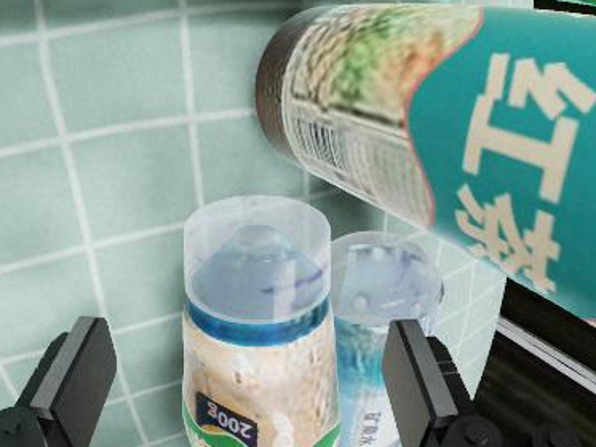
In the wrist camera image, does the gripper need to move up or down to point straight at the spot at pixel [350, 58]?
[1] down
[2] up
[2]
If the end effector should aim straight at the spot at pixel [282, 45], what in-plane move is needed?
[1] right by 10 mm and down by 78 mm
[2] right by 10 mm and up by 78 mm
[2]
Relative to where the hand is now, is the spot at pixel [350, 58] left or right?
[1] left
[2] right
[2]
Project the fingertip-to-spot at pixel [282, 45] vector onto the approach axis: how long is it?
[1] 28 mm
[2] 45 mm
[2]
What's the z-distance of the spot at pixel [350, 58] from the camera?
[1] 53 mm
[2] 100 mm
[2]
